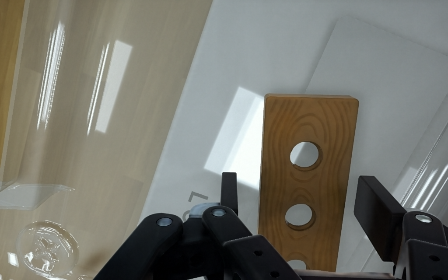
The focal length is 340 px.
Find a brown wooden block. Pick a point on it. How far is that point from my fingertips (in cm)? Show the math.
Where the fingertips would meet: pixel (294, 187), depth ≈ 16.9 cm
Brown wooden block: pixel (302, 120), depth ≈ 14.5 cm
Ahead = object depth - fingertip depth = 14.5 - 16.9 = -2.4 cm
Right of the fingertips ≈ -0.2 cm
Down from the fingertips ≈ -3.3 cm
Distance = √(ahead² + right² + down²) = √((-2.4)² + (-0.2)² + (-3.3)²) = 4.1 cm
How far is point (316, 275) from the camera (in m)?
0.09
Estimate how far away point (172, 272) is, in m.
0.12
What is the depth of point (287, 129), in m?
0.15
